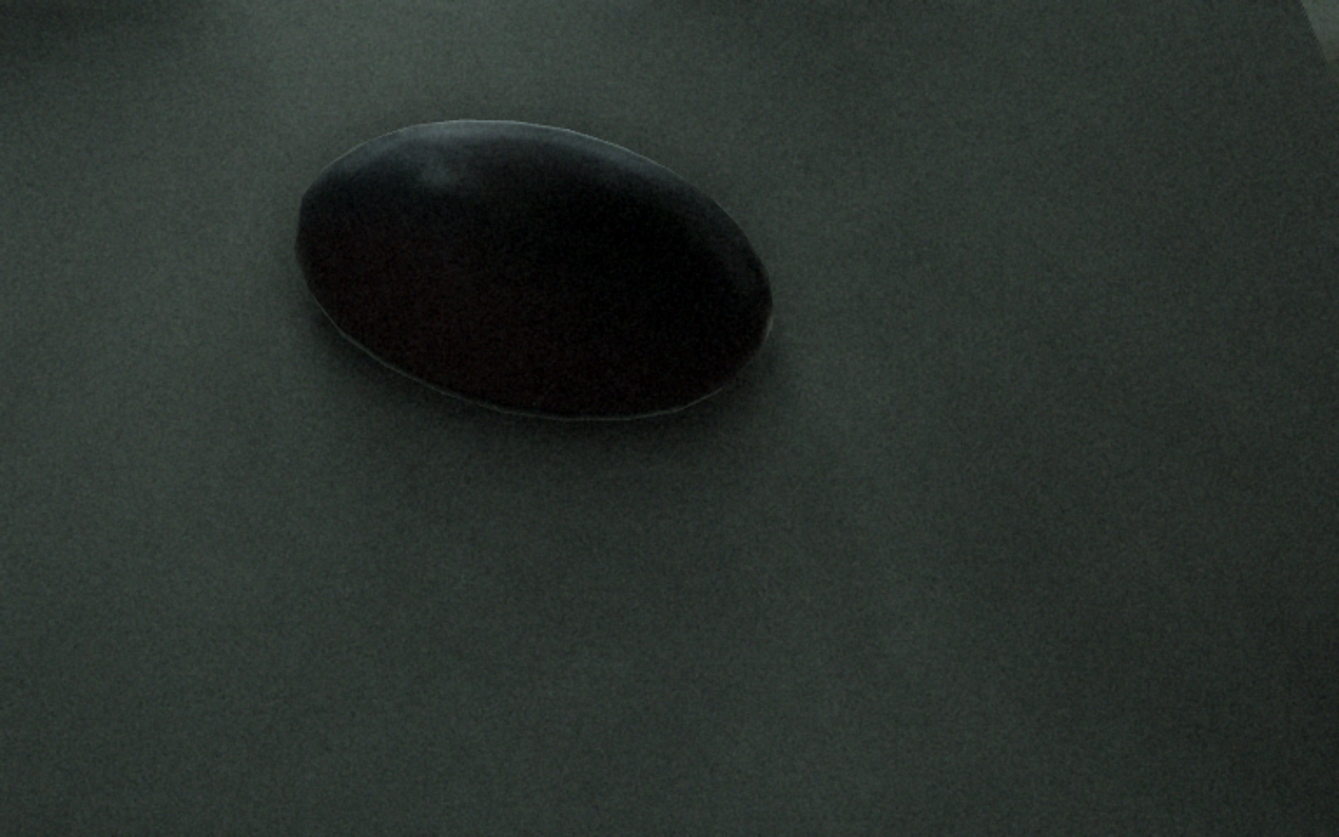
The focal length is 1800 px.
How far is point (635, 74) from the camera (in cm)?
41.8
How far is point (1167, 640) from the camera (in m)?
0.363
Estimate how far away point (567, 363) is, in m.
0.349
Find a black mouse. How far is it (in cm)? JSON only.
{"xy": [672, 288], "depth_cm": 35.4}
